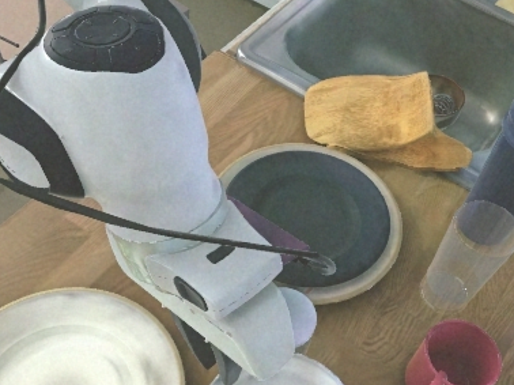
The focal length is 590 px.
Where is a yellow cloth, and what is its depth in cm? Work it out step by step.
Location: (385, 114)
Opposite edges: (388, 76), (388, 163)
Span in pixels = 163 − 76 = 87 px
True span ≈ 12.4 cm
Distance from the camera = focal length × true span ÷ span in pixels = 590 × 12.4 ÷ 87 = 84.1 cm
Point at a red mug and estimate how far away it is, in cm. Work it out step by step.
Location: (471, 365)
Opposite edges: (405, 371), (500, 371)
Span in pixels = 500 − 405 = 95 px
True span ≈ 10.3 cm
Distance from the camera = focal length × true span ÷ span in pixels = 590 × 10.3 ÷ 95 = 64.0 cm
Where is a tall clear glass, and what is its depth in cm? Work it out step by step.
Location: (452, 276)
Opposite edges: (443, 236), (489, 277)
Span in pixels = √((489 − 443)² + (277 − 236)²) = 62 px
True span ≈ 6.7 cm
Distance from the camera = focal length × true span ÷ span in pixels = 590 × 6.7 ÷ 62 = 63.8 cm
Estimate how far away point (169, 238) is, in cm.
39.5
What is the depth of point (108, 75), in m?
0.317
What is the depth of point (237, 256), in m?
0.405
